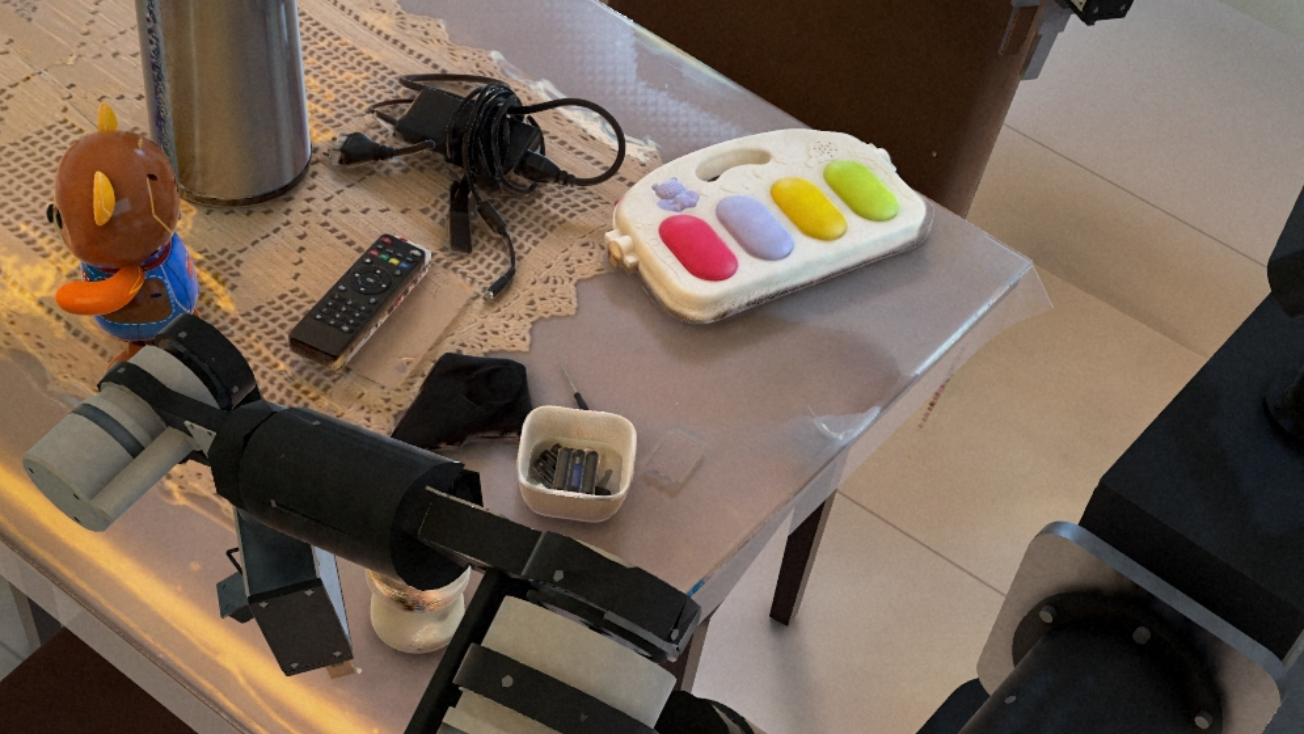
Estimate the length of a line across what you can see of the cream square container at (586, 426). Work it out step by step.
Real span: about 8.7 cm
Opposite edges: (517, 457), (634, 471)
Span in pixels = sqrt((634 - 517)^2 + (471 - 457)^2) = 118 px
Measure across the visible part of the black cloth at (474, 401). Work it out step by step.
Real span: about 9.2 cm
Opposite edges: (411, 401), (530, 401)
Span in pixels = 530 - 411 = 119 px
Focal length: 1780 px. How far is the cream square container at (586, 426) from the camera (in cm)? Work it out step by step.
Depth = focal length * real span / span in pixels = 1780 * 8.7 / 118 = 131.2 cm
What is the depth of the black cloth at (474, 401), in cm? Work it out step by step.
Depth = focal length * real span / span in pixels = 1780 * 9.2 / 119 = 137.6 cm
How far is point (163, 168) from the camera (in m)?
1.266
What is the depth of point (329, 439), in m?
0.846
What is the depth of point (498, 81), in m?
1.621
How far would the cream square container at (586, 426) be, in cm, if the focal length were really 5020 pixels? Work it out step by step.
Depth = focal length * real span / span in pixels = 5020 * 8.7 / 118 = 370.1 cm
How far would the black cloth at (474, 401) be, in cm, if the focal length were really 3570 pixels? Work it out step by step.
Depth = focal length * real span / span in pixels = 3570 * 9.2 / 119 = 276.0 cm
